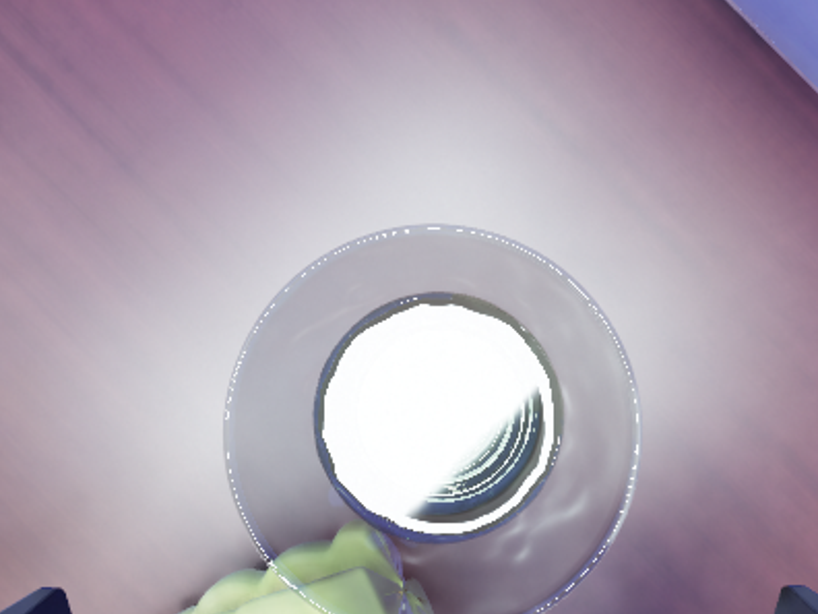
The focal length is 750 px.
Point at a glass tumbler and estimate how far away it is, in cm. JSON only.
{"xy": [484, 381], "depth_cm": 19.6}
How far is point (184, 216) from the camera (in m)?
0.23
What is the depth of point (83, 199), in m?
0.23
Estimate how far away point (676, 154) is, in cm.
23.6
